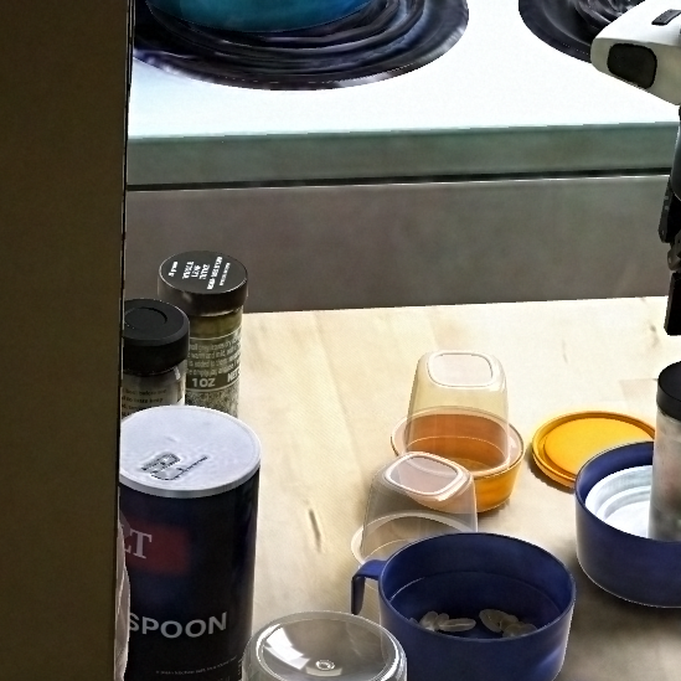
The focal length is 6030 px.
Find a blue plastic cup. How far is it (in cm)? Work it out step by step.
Pixel: (496, 669)
Edge pixels: (379, 618), (571, 618)
Span in the image = 571 - 379 = 192 px
Physical span: about 10.3 cm
Depth = focal length * physical span / span in the image = 6030 * 10.3 / 192 = 323.5 cm
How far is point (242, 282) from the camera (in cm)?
338.8
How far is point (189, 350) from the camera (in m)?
3.325
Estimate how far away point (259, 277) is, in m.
3.801
